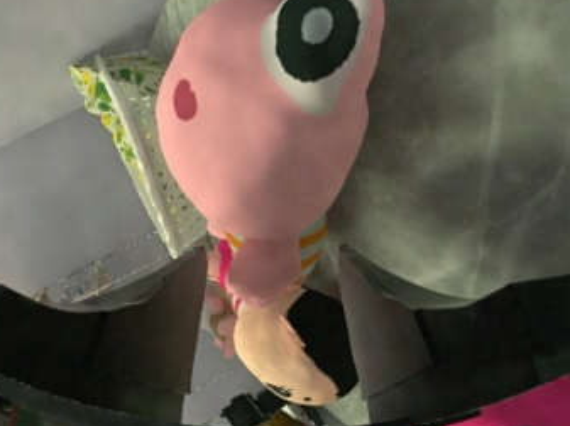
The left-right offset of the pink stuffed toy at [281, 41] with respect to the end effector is 0.8 centimetres to the right.
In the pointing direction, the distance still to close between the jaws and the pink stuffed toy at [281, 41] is 1.0 centimetres.
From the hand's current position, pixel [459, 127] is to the right.
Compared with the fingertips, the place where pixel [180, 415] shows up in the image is lower.
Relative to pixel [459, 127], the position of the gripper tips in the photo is lower.
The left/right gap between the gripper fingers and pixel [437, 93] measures 6.8 centimetres to the right.
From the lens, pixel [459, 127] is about 11.3 centimetres away.
